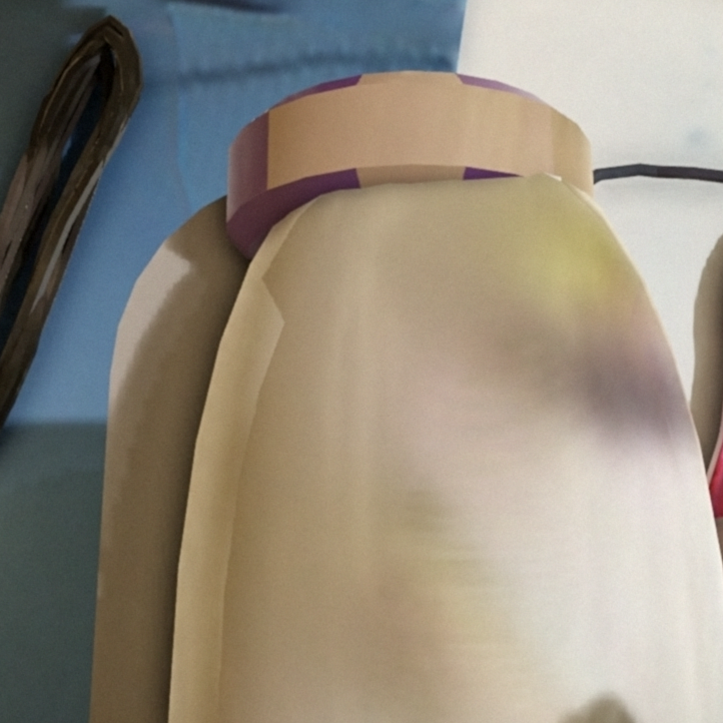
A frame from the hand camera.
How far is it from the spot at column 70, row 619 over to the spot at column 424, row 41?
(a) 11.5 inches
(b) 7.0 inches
b

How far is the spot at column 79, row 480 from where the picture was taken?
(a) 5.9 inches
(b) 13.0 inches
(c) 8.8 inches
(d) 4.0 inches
b

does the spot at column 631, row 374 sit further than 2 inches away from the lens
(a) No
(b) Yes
b

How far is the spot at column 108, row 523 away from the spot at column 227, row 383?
1.1 inches

